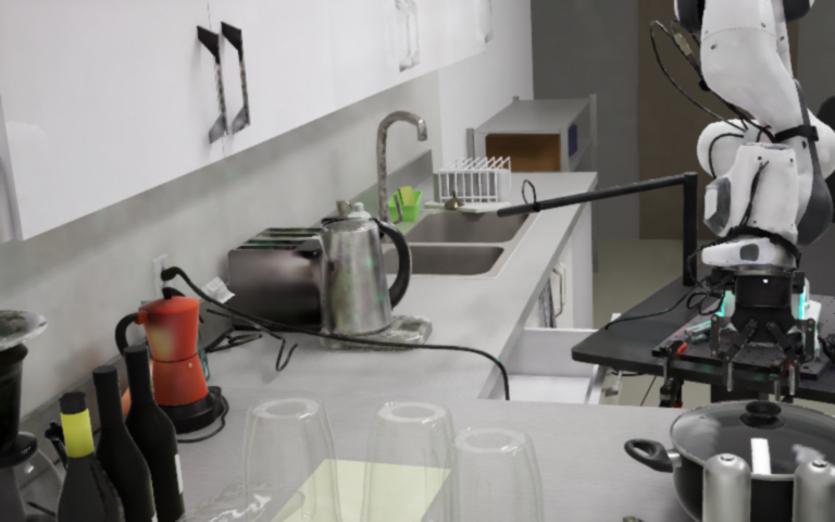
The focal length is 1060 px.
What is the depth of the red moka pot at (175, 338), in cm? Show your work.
True size ≈ 18.4 cm
Edge pixels: (154, 300), (166, 405)
Apparent size = √((166 − 154)² + (405 − 300)²) = 106 px
Distance from the camera = focal length × true size ÷ apparent size = 1060 × 18.4 ÷ 106 = 184.0 cm
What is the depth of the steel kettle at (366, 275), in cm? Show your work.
True size ≈ 24.0 cm
Edge pixels: (363, 219), (371, 334)
Apparent size = √((371 − 363)² + (334 − 219)²) = 115 px
Distance from the camera = focal length × true size ÷ apparent size = 1060 × 24.0 ÷ 115 = 221.2 cm
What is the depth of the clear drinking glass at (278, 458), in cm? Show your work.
True size ≈ 11.9 cm
Edge pixels: (242, 458), (336, 458)
Apparent size = 336 − 242 = 94 px
Distance from the camera = focal length × true size ÷ apparent size = 1060 × 11.9 ÷ 94 = 134.2 cm
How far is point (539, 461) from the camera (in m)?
1.657
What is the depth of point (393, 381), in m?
2.026
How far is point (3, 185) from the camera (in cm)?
114.3
